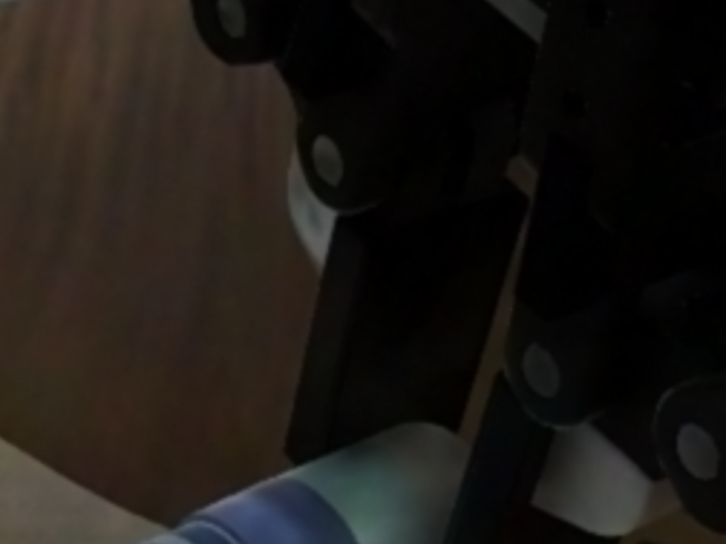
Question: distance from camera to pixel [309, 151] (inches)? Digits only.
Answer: 9.0

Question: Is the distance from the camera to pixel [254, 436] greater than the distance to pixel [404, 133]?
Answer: Yes.

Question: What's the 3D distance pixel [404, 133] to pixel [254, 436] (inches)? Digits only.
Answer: 5.7

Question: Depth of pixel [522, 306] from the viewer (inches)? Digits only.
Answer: 8.2

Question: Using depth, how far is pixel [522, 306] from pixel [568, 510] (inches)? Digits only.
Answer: 1.0

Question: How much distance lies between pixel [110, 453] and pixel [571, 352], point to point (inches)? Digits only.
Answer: 6.2

